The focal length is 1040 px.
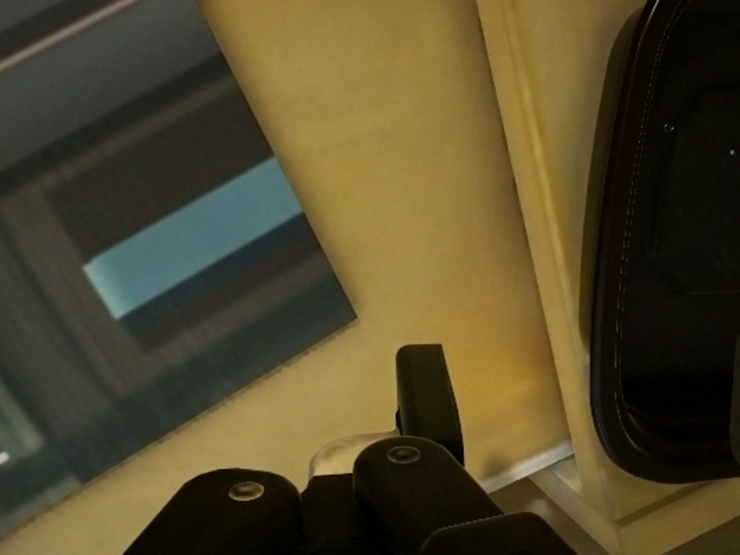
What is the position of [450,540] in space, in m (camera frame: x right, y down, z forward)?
(0.007, 0.024, 0.095)

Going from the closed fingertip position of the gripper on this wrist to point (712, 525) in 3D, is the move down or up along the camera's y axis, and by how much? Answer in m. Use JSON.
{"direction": "down", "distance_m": 0.066}

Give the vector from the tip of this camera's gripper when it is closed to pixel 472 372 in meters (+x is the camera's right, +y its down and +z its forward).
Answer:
(0.000, 0.014, 0.180)

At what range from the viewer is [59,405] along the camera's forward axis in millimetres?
297

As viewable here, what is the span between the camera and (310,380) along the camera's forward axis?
32.8cm

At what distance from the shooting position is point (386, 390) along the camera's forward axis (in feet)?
1.11

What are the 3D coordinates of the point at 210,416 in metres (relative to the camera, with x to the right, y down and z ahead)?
(-0.049, 0.043, 0.319)

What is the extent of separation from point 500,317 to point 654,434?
2.89 inches

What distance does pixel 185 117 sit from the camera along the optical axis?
28.6cm

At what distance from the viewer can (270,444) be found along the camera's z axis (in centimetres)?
32.9

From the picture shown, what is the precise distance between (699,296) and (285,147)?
5.39 inches

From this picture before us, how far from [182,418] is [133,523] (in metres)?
0.04

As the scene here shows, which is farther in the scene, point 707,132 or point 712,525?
point 712,525

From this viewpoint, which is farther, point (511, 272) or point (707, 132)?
point (511, 272)

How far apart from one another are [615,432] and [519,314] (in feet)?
0.26

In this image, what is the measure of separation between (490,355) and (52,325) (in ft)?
0.47

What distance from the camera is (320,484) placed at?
0.13m

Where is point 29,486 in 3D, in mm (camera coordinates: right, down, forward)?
(-98, 60, 300)

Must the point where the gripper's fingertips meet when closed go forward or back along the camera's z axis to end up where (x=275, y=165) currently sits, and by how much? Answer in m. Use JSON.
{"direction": "forward", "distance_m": 0.130}

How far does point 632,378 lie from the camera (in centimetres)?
32.0

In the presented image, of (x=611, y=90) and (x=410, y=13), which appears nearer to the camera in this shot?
(x=611, y=90)

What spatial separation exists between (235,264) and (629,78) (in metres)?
0.12

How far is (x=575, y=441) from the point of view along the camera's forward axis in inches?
13.59

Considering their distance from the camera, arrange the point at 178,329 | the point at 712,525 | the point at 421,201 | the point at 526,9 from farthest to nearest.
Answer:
the point at 712,525, the point at 421,201, the point at 178,329, the point at 526,9

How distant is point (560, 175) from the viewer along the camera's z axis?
0.30m

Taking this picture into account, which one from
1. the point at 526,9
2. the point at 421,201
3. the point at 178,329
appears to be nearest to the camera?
the point at 526,9

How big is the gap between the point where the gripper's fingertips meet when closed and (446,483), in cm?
6.2
